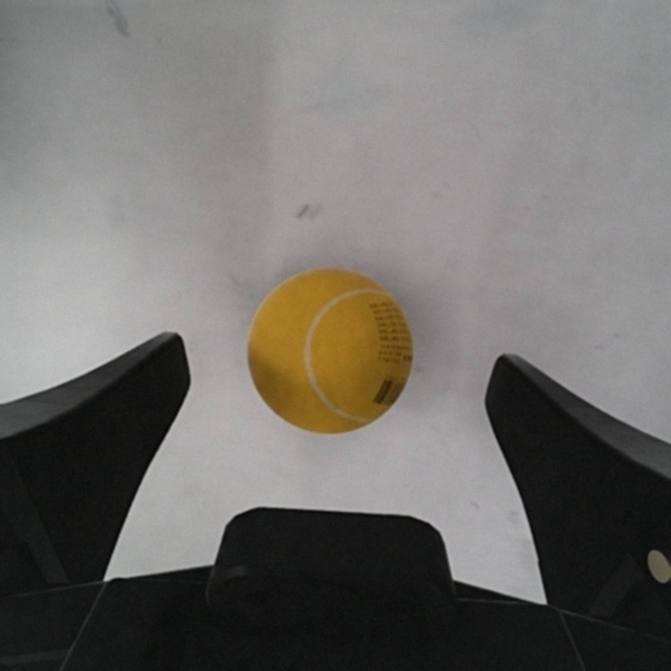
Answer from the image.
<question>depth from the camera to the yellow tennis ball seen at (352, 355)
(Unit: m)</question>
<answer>The depth is 0.117 meters.</answer>
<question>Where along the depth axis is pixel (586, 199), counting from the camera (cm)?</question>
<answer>Close to 16.7 centimeters.</answer>
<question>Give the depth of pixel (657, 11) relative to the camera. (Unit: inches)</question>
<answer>Around 6.1 inches.</answer>
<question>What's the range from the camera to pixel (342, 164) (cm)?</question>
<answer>About 16.4 centimeters.</answer>
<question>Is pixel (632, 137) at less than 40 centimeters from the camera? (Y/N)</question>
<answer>Y</answer>
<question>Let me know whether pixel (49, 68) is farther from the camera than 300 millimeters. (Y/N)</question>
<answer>N</answer>
